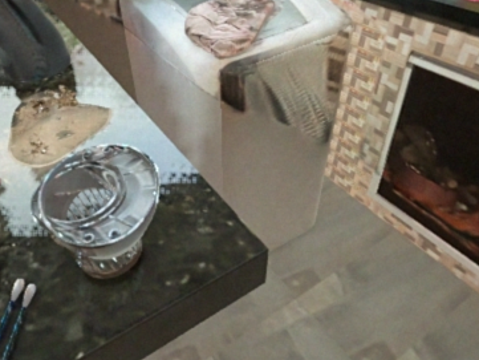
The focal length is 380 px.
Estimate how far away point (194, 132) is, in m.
1.077
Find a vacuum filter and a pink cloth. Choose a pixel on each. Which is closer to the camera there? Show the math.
Vacuum filter: at (113, 226), depth ≈ 23.6 cm
Pink cloth: at (205, 25), depth ≈ 95.4 cm
Depths: 23.6 < 95.4
Closer: vacuum filter
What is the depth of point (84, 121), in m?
0.434
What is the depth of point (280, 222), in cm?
134.3
